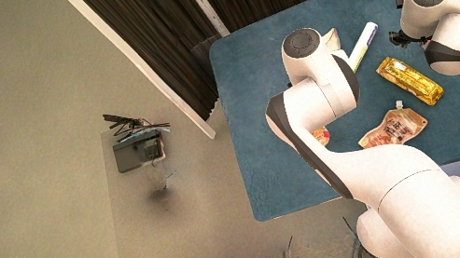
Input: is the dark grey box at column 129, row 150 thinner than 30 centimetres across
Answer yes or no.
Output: yes
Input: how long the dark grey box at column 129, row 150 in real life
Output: approximately 30 centimetres
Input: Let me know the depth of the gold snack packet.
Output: approximately 126 centimetres
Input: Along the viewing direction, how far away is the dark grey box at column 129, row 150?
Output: approximately 237 centimetres
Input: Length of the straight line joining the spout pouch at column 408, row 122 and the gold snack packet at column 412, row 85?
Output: approximately 11 centimetres
